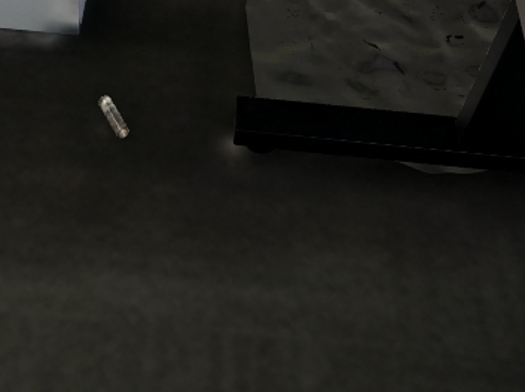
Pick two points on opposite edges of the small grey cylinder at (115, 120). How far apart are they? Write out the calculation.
Actual span ≈ 6.0 cm
Opposite edges: (102, 96), (124, 136)
Apparent span = √((124 - 102)² + (136 - 96)²) = 46 px
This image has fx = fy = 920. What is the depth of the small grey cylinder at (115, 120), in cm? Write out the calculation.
Depth = focal length × actual span / apparent span = 920 × 6.0 / 46 = 120.0 cm
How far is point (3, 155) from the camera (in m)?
1.109
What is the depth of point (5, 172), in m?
1.092
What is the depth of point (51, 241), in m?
1.034
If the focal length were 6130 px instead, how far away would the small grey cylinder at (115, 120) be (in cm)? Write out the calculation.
Depth = focal length × actual span / apparent span = 6130 × 6.0 / 46 = 799.6 cm
